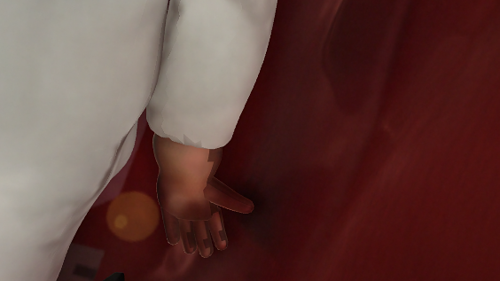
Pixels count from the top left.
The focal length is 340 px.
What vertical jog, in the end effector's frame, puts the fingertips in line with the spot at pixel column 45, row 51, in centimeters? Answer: up by 7.2
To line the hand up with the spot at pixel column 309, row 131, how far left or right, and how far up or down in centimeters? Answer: right by 4.6, up by 2.9
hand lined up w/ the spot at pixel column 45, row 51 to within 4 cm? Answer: nope
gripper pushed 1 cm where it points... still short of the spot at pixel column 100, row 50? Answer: yep
